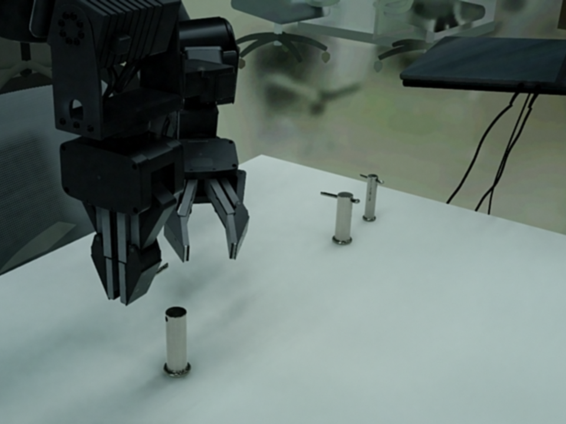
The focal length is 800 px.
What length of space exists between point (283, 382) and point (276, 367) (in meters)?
0.02

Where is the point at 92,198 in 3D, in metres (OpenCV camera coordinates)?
(-0.144, -0.010, 0.599)

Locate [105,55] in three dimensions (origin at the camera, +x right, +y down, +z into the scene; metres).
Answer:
(-0.120, -0.106, 0.535)

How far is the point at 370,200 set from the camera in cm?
107.1

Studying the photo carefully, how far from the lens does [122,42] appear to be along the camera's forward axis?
0.53 m

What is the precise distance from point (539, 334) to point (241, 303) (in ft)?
1.03

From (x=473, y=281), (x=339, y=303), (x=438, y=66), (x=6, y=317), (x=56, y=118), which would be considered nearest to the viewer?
(x=56, y=118)

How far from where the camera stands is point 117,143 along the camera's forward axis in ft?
1.90

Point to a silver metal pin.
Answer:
[174,361]

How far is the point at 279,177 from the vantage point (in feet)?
4.00

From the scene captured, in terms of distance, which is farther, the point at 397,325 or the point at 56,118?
the point at 397,325

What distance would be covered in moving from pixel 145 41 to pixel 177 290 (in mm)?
387

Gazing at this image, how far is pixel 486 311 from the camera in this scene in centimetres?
87.7

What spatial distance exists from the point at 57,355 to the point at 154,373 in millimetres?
100

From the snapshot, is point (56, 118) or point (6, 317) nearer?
point (56, 118)

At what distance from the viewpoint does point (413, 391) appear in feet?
2.43

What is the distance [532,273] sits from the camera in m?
0.96

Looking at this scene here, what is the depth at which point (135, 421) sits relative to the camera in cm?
68.2
